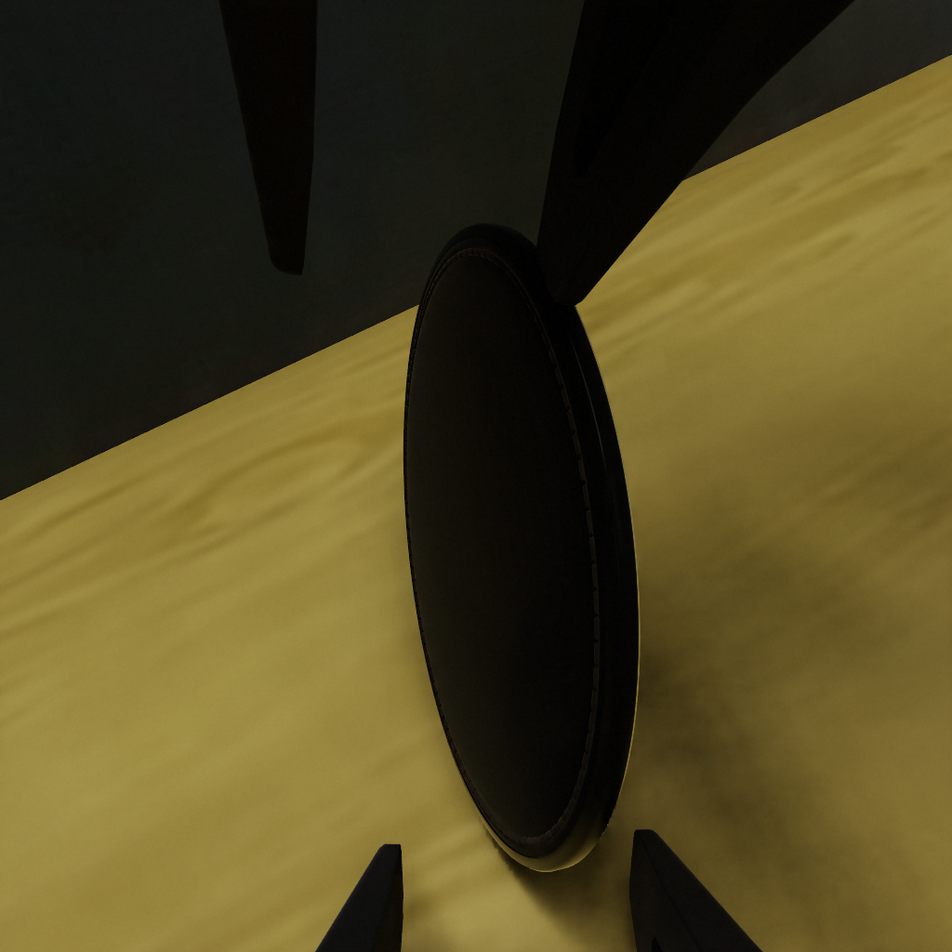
Operator: Want to know: the spot at (619,320) or the spot at (614,268), nearer the gripper tips?
Robot: spot at (619,320)
Operator: Hey, is the spot at (870,168) within 17 cm of your fingertips right now?
Robot: No.
